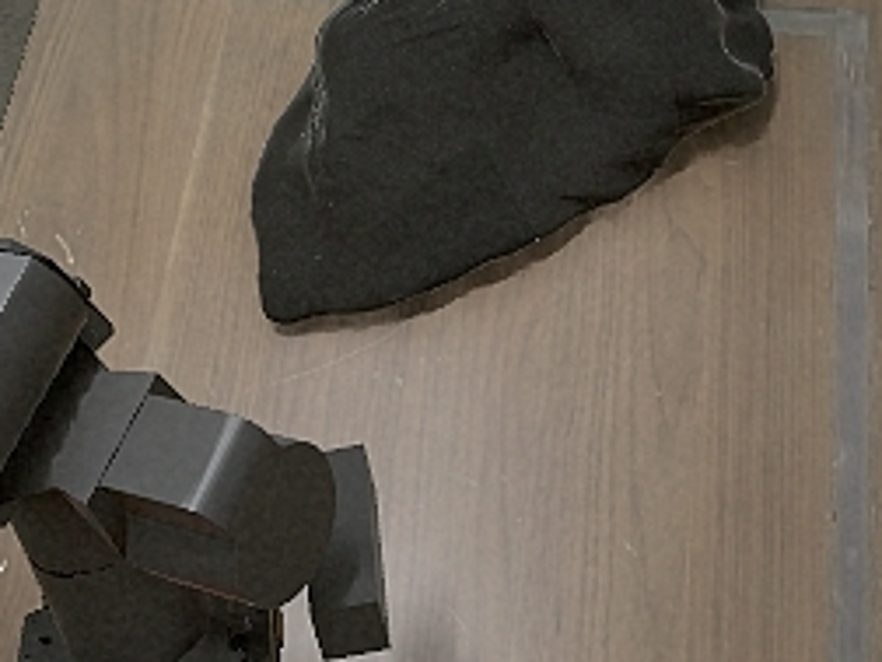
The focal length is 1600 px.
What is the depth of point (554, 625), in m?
0.74
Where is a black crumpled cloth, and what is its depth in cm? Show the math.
Pixel: (523, 96)
Edges: (252, 190), (758, 6)
Apparent span = √((758 − 252)² + (190 − 6)²) = 538 px
Physical span ≈ 28.8 cm
Depth = focal length × physical span ÷ apparent span = 1600 × 28.8 ÷ 538 = 85.7 cm
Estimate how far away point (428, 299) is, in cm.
82.2
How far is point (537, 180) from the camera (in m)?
0.81
